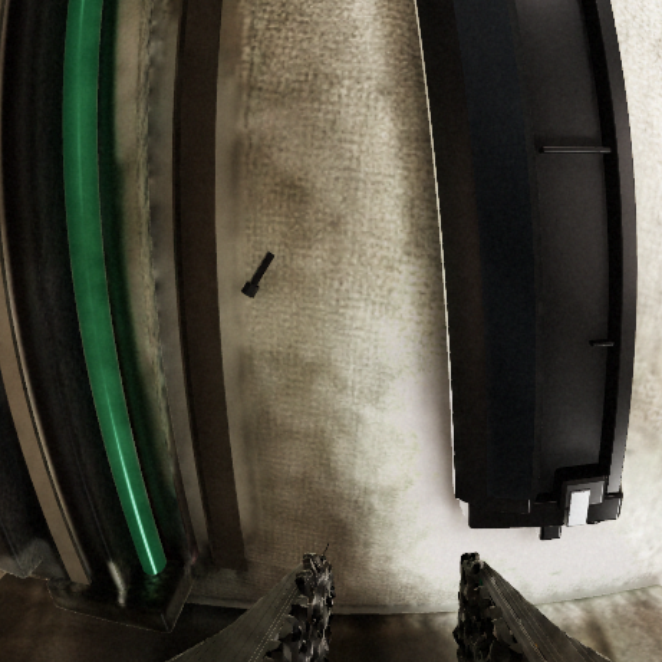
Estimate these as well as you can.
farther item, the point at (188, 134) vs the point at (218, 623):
the point at (218, 623)
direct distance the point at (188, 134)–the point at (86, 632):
21.1 centimetres
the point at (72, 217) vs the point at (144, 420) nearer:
the point at (72, 217)
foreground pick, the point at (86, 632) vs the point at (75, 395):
the point at (75, 395)
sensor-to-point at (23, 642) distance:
16.1 centimetres
